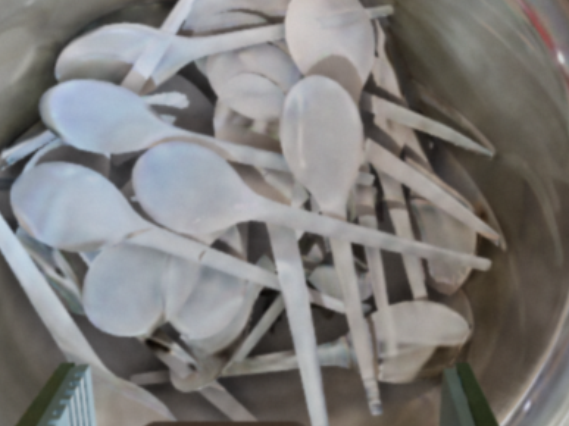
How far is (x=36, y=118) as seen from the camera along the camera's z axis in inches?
15.34

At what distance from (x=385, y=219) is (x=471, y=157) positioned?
0.186 ft

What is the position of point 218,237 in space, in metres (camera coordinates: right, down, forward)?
(-0.030, 0.011, 0.360)

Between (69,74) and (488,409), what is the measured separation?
0.276m

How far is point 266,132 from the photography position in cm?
37.5

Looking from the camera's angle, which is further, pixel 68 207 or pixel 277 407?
pixel 277 407

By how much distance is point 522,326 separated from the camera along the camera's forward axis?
317mm

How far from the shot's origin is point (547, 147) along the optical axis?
1.078 feet

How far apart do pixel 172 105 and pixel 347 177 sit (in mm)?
108

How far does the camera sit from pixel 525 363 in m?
0.298

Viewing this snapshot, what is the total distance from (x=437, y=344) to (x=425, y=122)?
0.349ft

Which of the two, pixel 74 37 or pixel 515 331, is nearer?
pixel 515 331

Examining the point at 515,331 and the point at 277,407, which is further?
the point at 277,407

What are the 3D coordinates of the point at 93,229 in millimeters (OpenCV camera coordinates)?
(-88, 8, 362)

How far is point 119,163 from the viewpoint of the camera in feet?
1.330

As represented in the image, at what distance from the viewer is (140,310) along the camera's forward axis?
35.6 centimetres

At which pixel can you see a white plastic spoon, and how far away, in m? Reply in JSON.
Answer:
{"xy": [86, 105], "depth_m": 0.369}

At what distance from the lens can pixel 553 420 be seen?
27.6cm
